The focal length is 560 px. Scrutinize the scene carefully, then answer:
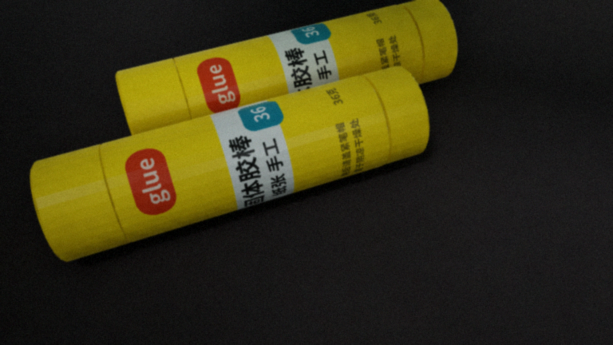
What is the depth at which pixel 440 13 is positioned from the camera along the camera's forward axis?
0.197 metres

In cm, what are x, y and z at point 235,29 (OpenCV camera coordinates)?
(-3.1, -6.2, 24.3)

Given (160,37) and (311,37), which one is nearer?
(311,37)

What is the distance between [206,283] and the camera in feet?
0.542

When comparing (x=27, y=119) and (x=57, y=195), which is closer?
(x=57, y=195)

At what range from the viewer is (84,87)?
22.1 cm

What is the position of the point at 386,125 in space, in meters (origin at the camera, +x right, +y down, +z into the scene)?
(0.024, -0.014, 0.169)

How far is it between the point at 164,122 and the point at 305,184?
0.049 m

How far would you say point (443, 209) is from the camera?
180 mm

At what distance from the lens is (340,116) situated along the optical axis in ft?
0.546

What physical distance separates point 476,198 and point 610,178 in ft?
0.153

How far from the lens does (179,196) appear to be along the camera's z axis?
0.157m

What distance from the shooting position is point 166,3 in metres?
0.256

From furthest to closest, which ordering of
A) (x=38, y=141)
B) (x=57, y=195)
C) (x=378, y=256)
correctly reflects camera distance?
(x=38, y=141)
(x=378, y=256)
(x=57, y=195)

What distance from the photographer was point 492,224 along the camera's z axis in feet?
0.579

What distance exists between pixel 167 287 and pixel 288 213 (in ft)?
0.143

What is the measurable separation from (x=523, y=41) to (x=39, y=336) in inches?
8.22
